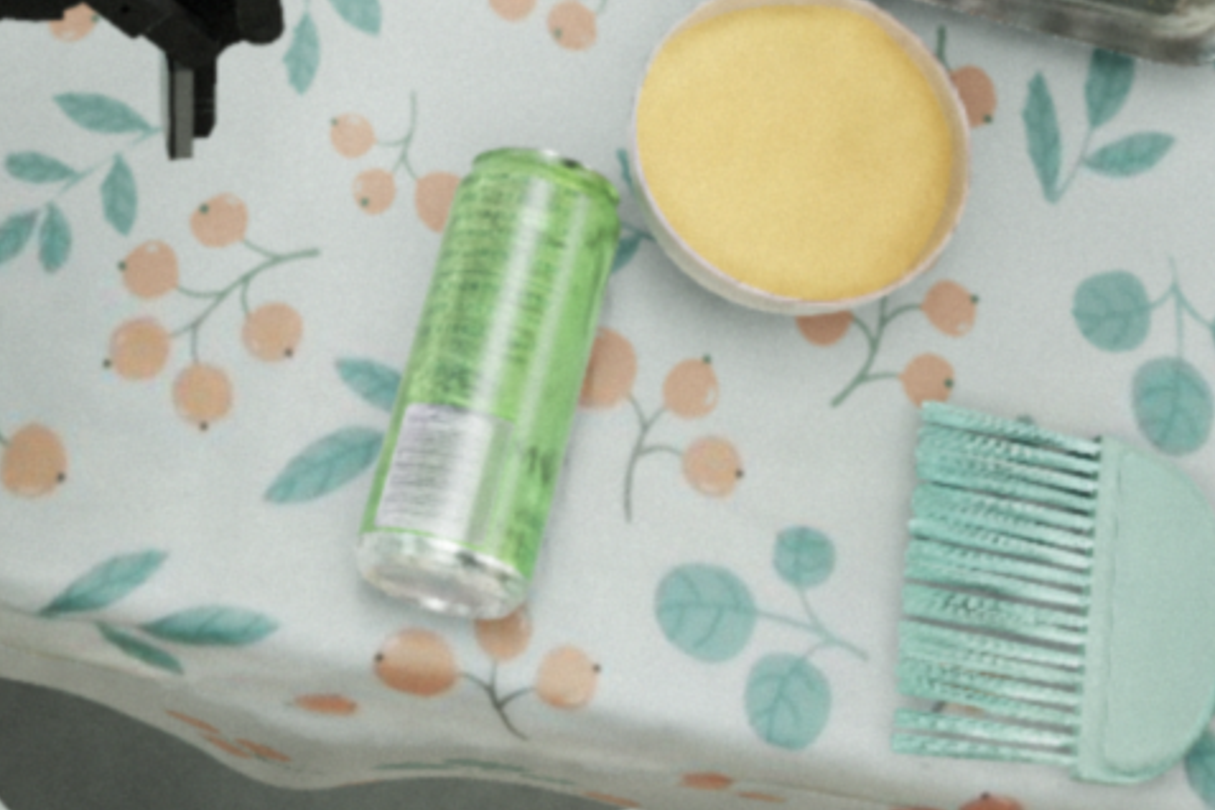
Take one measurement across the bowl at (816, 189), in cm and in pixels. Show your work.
Actual size ~ 11.8 cm
Edges: (626, 147), (972, 147)
Size in pixels = 972 - 626 = 346 px
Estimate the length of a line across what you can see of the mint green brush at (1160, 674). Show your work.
Actual size ~ 10.4 cm
Edges: (1143, 781), (1192, 481)
Size in pixels = sqrt((1192 - 1143)**2 + (781 - 481)**2) = 304 px
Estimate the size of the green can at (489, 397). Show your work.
Actual size ~ 15.3 cm
Edges: (430, 608), (558, 153)
Size in pixels = sqrt((558 - 430)**2 + (608 - 153)**2) = 473 px
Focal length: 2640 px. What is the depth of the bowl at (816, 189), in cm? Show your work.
Distance = focal length * actual size / size in pixels = 2640 * 11.8 / 346 = 90.0 cm
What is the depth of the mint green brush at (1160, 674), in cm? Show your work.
Distance = focal length * actual size / size in pixels = 2640 * 10.4 / 304 = 90.3 cm
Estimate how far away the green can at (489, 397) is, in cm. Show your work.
Distance = focal length * actual size / size in pixels = 2640 * 15.3 / 473 = 85.4 cm
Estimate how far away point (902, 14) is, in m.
0.965
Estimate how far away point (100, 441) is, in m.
0.857
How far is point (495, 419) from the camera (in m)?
0.822
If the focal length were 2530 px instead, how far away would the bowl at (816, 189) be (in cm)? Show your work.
Distance = focal length * actual size / size in pixels = 2530 * 11.8 / 346 = 86.3 cm
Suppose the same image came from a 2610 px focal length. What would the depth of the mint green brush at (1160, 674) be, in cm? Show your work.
Distance = focal length * actual size / size in pixels = 2610 * 10.4 / 304 = 89.3 cm
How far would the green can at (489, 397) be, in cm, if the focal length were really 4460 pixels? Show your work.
Distance = focal length * actual size / size in pixels = 4460 * 15.3 / 473 = 144.3 cm
